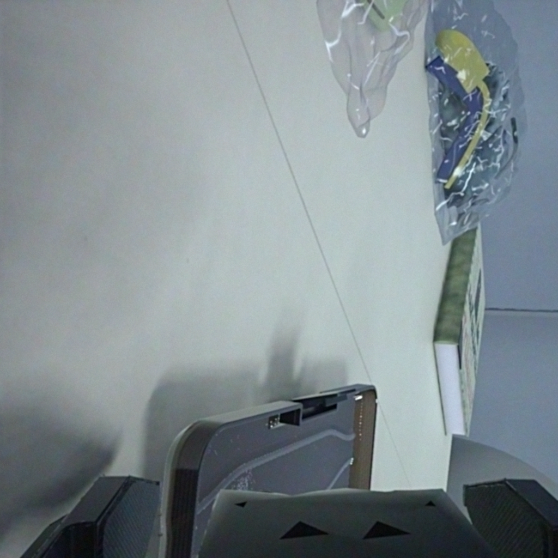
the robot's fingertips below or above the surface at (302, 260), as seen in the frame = Below.
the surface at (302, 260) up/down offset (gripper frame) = 7 cm up.
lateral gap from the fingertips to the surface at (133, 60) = 5 cm left.
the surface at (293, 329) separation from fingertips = 13 cm.
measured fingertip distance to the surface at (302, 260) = 15 cm.
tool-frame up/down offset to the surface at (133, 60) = 12 cm up.
